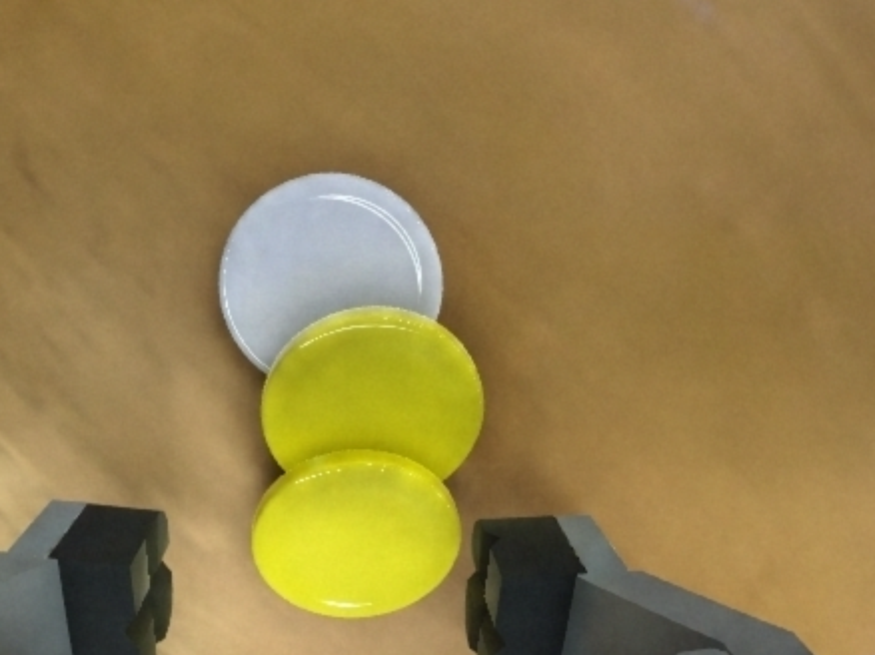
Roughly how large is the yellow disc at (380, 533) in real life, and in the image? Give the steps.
Actual size ≈ 2.9 cm
Endpoints: (251, 533), (461, 533)
Size in the image = 461 - 251 = 210 px
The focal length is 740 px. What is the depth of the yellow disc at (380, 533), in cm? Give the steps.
Distance from the camera = focal length × actual size / size in the image = 740 × 2.9 / 210 = 10.2 cm
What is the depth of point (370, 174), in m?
0.098
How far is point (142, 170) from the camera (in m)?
0.099
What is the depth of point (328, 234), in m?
0.095
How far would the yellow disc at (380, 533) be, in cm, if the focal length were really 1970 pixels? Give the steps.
Distance from the camera = focal length × actual size / size in the image = 1970 × 2.9 / 210 = 27.2 cm
